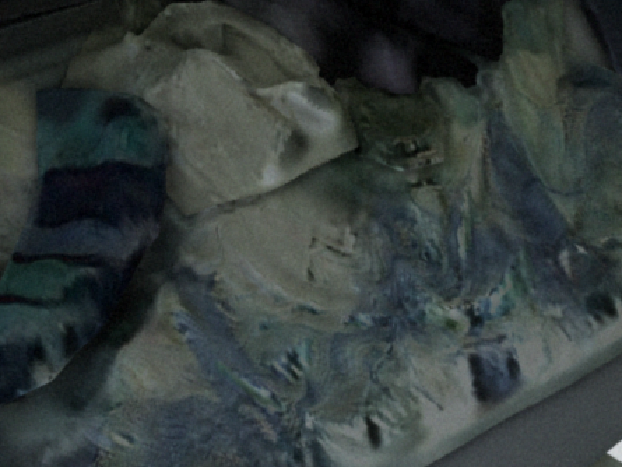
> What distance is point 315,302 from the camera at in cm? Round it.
81 cm.
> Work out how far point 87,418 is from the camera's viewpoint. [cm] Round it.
77 cm.
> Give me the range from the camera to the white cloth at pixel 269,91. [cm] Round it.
78 cm.
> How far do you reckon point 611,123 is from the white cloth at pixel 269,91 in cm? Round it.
46 cm.
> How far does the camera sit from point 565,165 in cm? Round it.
81 cm.
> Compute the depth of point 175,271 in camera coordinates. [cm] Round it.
83 cm.
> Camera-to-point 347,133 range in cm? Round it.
81 cm.
